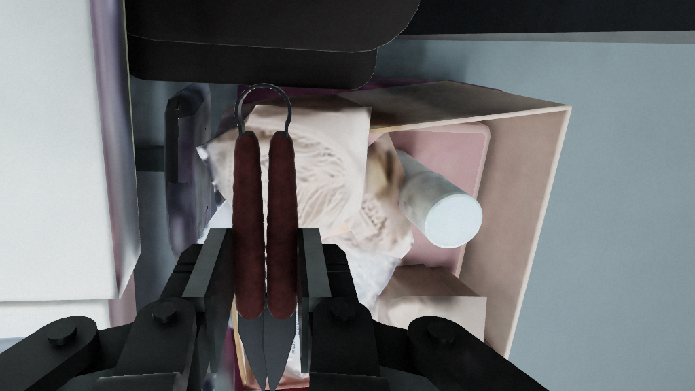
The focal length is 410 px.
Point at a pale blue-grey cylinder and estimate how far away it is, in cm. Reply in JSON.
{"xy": [453, 223], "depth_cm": 42.0}
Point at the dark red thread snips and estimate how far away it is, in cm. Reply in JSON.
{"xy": [277, 311], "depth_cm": 12.8}
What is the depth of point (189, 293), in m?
0.093
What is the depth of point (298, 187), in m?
0.450
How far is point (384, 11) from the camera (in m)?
0.361
